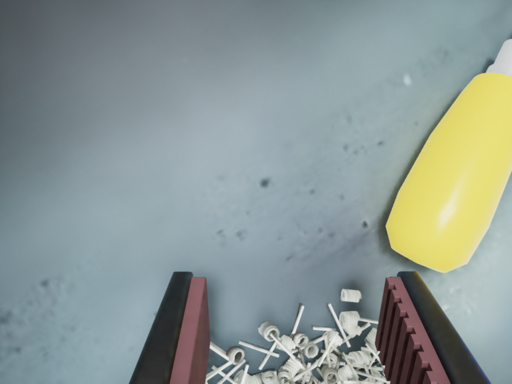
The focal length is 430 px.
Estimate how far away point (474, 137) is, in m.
0.116
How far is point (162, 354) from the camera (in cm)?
7.2
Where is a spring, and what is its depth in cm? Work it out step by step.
Pixel: (347, 317)
Edges: (344, 342), (353, 311)
Size in pixels = √((353 - 344)² + (342 - 311)²) = 32 px
Physical size ≈ 1.0 cm
Depth = focal length × physical size / size in pixels = 430 × 1.0 / 32 = 13.4 cm
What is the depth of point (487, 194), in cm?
11.4
